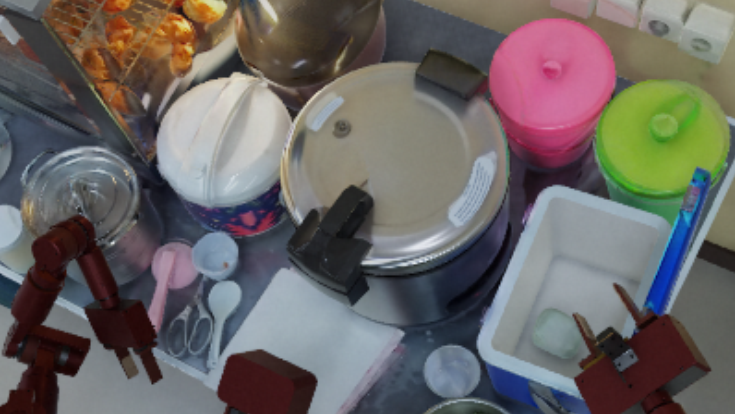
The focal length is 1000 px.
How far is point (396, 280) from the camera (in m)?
1.62
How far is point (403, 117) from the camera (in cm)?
165.5
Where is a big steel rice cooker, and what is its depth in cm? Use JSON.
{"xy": [361, 159], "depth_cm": 164.0}
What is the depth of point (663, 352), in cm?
117.2
